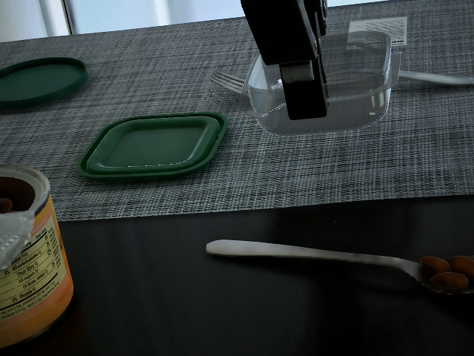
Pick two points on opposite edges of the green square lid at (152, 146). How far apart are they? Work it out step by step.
True span ≈ 9.0 cm
Opposite edges: (85, 151), (219, 143)
Span in pixels = √((219 − 85)² + (151 − 143)²) = 134 px
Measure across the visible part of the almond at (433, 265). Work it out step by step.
True span ≈ 1.3 cm
Opposite edges: (422, 265), (449, 265)
Span in pixels = 449 − 422 = 27 px
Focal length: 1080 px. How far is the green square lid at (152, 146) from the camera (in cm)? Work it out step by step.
Distance = focal length × true span ÷ span in pixels = 1080 × 9.0 ÷ 134 = 72.5 cm
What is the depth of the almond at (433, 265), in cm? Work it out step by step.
Distance = focal length × true span ÷ span in pixels = 1080 × 1.3 ÷ 27 = 52.0 cm
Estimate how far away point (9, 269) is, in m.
0.51
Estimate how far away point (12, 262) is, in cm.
50.6
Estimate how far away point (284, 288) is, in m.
0.53
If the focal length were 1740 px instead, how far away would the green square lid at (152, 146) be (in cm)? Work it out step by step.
Distance = focal length × true span ÷ span in pixels = 1740 × 9.0 ÷ 134 = 116.9 cm
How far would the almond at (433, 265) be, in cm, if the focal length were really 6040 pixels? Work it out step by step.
Distance = focal length × true span ÷ span in pixels = 6040 × 1.3 ÷ 27 = 290.8 cm
